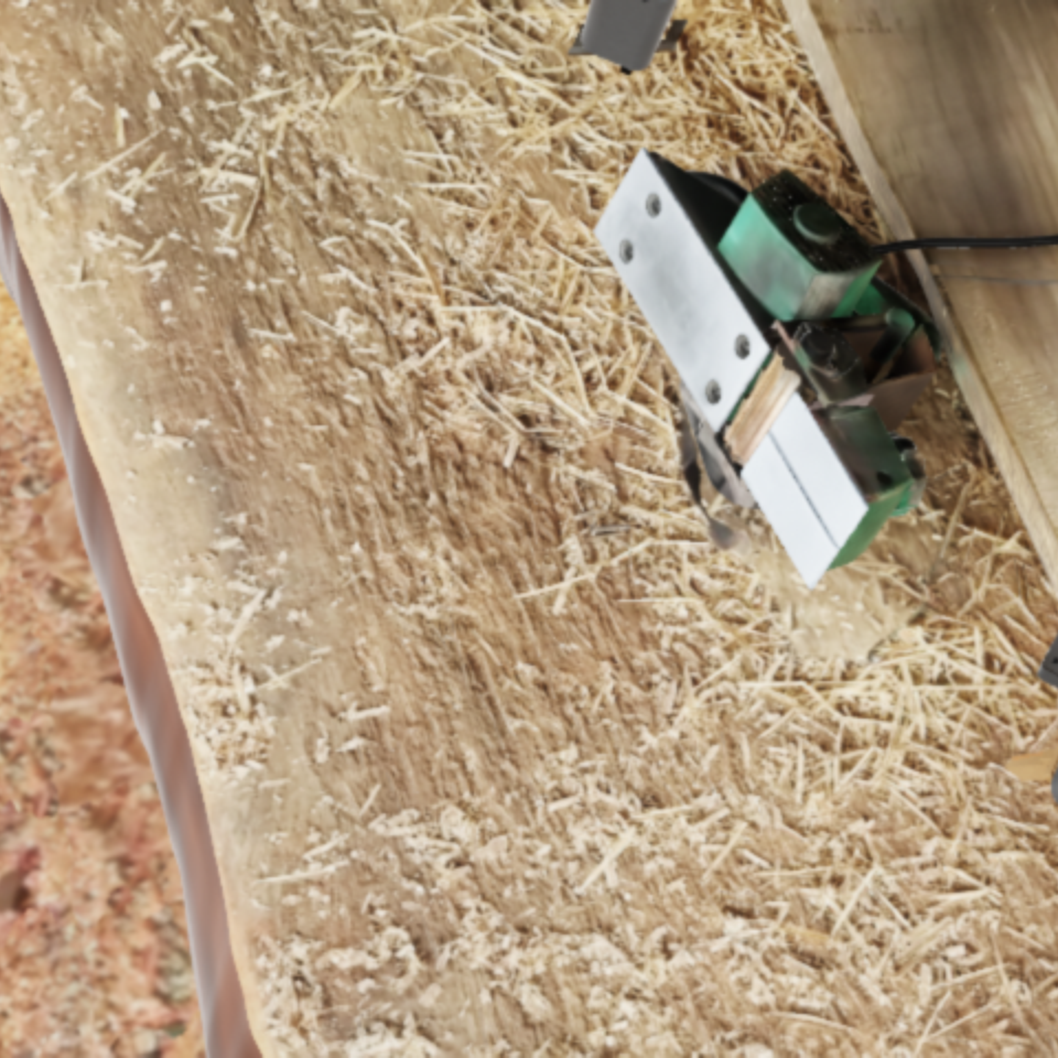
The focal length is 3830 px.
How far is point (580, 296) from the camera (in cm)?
251.8
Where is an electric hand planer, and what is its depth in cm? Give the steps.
Location: (805, 459)
Edge pixels: (631, 165), (909, 511)
Span in pixels = √((909 - 631)² + (511 - 165)²) = 444 px
Physical span ≈ 28.7 cm
Distance = focal length × physical span / span in pixels = 3830 × 28.7 / 444 = 247.6 cm
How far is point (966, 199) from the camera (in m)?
2.46
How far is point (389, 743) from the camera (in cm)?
234.0
